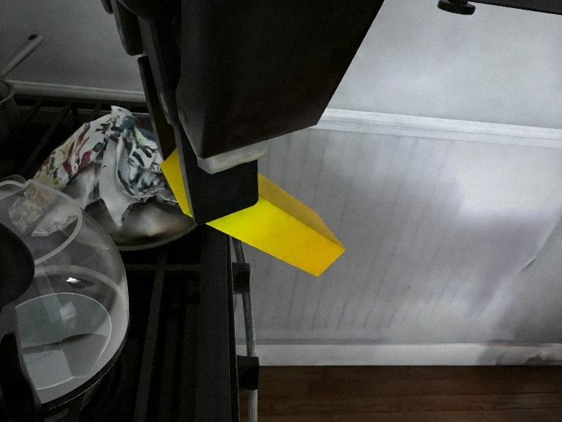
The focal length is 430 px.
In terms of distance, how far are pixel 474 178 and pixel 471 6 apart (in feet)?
2.283

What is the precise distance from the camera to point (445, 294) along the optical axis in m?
1.382

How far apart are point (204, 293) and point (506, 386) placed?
1526 millimetres

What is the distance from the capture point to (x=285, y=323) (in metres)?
1.383

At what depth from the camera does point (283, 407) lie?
138.4 cm

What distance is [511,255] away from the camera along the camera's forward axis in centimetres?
130.7

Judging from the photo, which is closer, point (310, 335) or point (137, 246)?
point (137, 246)

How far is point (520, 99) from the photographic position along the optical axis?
1.008 meters

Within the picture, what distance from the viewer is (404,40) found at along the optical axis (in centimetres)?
89.9

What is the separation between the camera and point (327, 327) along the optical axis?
141.7 centimetres

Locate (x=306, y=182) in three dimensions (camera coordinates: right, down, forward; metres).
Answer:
(0.063, -0.070, 1.073)

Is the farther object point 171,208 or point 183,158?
point 171,208

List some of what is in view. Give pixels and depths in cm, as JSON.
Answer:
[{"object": "stove grates", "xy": [208, 346], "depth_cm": 41.0}, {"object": "yellow block", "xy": [281, 232], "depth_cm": 16.2}]

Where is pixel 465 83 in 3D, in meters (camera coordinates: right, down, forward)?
(0.414, -0.286, 0.970)

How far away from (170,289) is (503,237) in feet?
3.549

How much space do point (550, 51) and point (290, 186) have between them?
2.129ft

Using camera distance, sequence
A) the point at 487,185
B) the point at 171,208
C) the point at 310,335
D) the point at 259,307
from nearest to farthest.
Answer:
1. the point at 171,208
2. the point at 487,185
3. the point at 259,307
4. the point at 310,335

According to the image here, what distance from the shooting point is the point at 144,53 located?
0.134m
